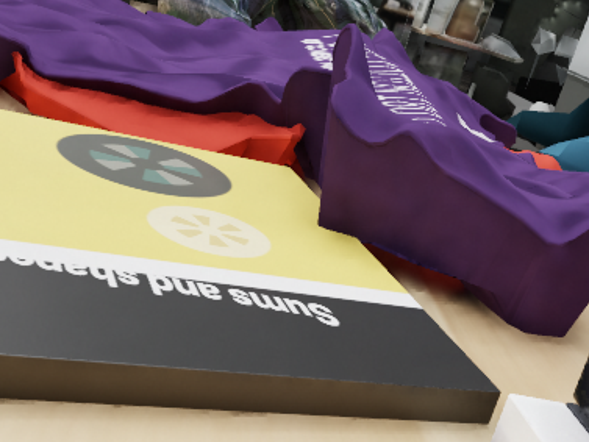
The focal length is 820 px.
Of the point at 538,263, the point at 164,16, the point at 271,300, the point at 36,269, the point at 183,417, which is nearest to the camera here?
the point at 183,417

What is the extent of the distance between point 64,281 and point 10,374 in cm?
3.8

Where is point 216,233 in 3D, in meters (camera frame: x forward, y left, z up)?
(0.267, 0.025, -0.004)

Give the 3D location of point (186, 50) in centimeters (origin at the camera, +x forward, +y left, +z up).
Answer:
(55.5, 7.2, 11.5)

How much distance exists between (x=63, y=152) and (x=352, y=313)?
0.130 metres

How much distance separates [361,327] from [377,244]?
7.8 cm

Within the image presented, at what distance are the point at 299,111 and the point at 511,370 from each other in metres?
0.177

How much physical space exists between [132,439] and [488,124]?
1.662 feet

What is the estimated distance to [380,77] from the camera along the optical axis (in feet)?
1.780

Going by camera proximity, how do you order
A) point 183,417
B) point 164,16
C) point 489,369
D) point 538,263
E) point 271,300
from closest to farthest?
point 183,417 → point 271,300 → point 489,369 → point 538,263 → point 164,16

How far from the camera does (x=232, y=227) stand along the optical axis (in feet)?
0.908

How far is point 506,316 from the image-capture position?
0.292 meters

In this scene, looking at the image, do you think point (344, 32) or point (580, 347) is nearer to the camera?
point (580, 347)

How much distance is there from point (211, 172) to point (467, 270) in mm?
110

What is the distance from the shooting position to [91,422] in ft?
0.566

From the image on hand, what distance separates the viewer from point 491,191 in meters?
0.275

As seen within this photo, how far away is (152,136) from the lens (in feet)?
1.246

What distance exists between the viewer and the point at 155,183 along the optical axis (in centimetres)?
29.8

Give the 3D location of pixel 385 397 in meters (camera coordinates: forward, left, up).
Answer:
(0.202, -0.022, -0.043)

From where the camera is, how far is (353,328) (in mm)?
226

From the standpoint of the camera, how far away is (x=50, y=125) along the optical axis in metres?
0.330

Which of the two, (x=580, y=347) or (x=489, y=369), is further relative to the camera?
(x=580, y=347)

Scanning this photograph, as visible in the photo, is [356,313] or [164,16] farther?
[164,16]
